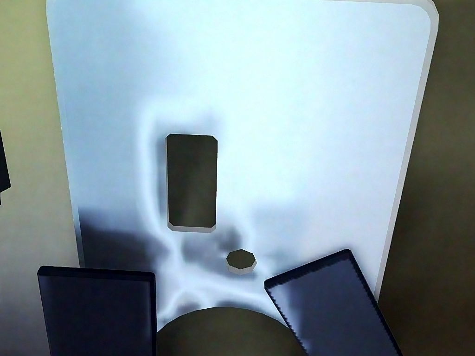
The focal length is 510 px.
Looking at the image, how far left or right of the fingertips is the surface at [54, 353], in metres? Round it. Left by 0.04 m.
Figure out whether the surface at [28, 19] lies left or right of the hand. Left.
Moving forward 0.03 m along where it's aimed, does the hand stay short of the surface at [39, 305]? Yes.
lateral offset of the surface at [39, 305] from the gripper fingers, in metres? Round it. Left by 0.07 m.
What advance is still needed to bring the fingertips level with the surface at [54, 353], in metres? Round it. About 0.01 m.
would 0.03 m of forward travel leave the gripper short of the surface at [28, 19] Yes.
